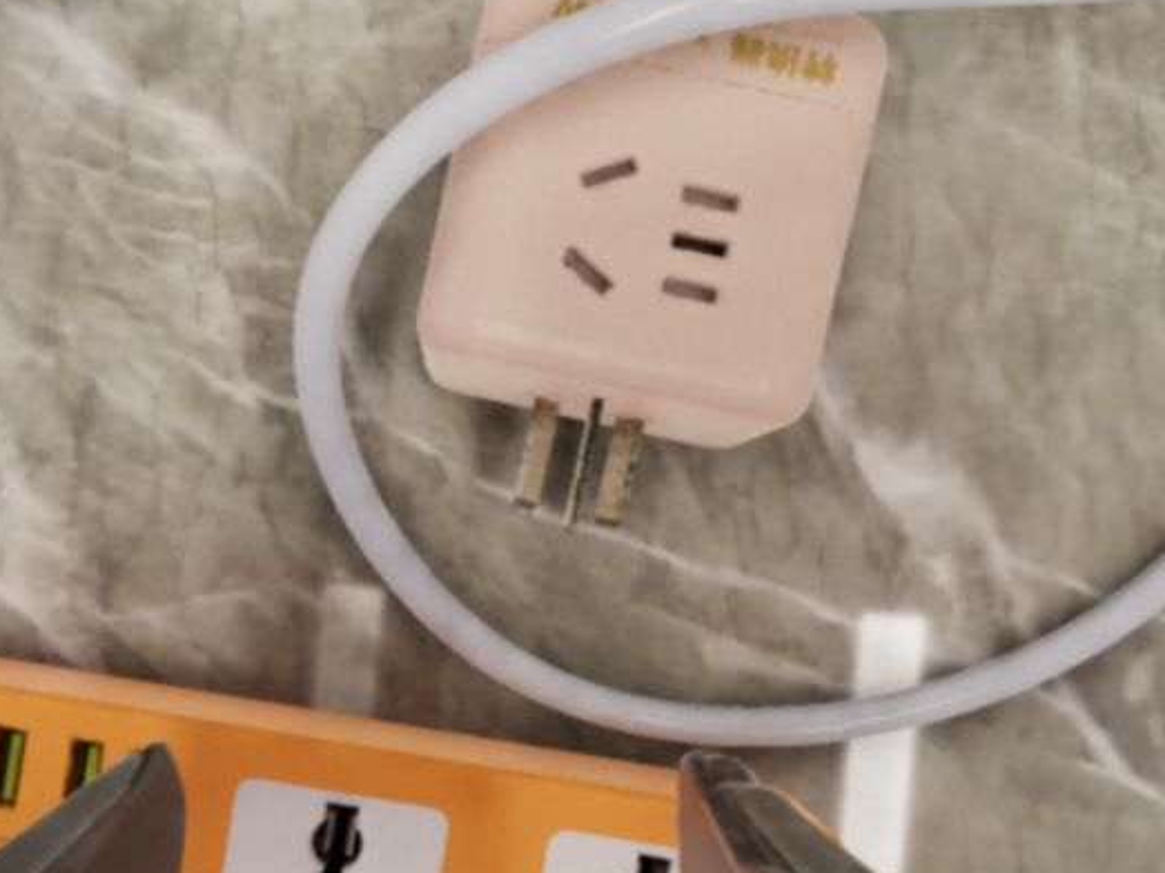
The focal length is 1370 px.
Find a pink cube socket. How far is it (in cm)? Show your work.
Position in the image: (656, 246)
Endpoints: (439, 212), (832, 301)
Span in the image = √((832 - 439)² + (301 - 212)²) = 403 px
Physical span ≈ 5.6 cm
Depth = focal length × physical span / span in the image = 1370 × 5.6 / 403 = 19.0 cm
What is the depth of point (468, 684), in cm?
24.6
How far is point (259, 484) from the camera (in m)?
0.246
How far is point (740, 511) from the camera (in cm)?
24.5
